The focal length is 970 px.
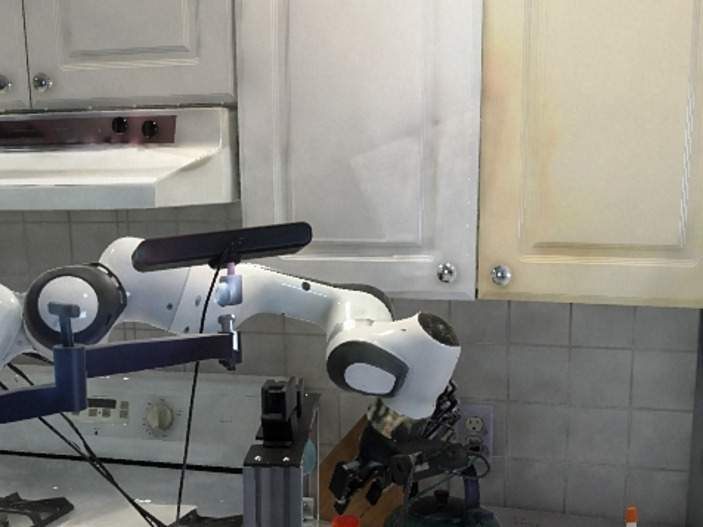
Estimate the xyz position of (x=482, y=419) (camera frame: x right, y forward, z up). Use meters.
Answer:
(0.248, 1.818, -0.299)

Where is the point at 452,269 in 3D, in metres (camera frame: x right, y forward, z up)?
(0.152, 1.468, -0.011)

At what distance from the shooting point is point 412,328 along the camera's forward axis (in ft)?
4.263

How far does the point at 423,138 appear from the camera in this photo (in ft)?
4.881

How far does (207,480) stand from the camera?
190.9 centimetres

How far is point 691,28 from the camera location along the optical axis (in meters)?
1.369

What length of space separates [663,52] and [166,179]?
0.730 metres

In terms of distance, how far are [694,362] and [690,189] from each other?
17.34 inches

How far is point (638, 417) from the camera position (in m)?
1.742

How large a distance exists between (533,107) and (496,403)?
2.014 ft

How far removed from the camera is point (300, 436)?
1.434 metres

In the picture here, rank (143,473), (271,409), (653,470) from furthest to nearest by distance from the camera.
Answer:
(143,473) → (653,470) → (271,409)

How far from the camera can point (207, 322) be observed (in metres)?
1.249

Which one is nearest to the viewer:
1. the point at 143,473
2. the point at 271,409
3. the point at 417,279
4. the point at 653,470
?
the point at 271,409

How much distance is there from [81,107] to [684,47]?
0.953 m

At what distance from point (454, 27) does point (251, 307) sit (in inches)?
20.05

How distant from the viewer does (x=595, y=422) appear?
5.788 feet

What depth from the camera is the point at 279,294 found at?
1.364 metres

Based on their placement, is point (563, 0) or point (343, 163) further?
point (343, 163)

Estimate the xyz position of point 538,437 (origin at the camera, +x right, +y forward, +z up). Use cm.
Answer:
(35.1, 179.7, -32.9)

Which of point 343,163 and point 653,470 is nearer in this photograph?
point 343,163

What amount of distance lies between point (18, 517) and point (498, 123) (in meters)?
1.255
